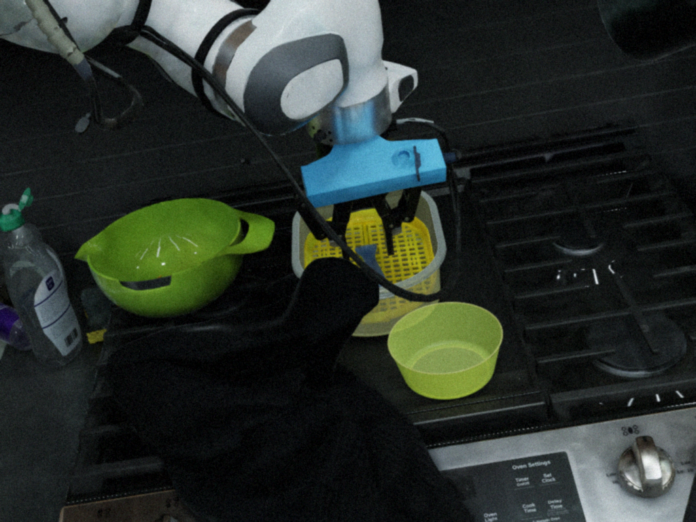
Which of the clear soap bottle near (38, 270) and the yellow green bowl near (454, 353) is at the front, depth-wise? the yellow green bowl
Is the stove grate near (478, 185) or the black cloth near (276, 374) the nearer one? the black cloth
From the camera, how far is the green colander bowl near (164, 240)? 4.2 ft
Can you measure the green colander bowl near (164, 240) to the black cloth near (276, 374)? 1.1 ft
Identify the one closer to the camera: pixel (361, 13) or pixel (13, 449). pixel (361, 13)
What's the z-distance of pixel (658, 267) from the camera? 4.1 ft
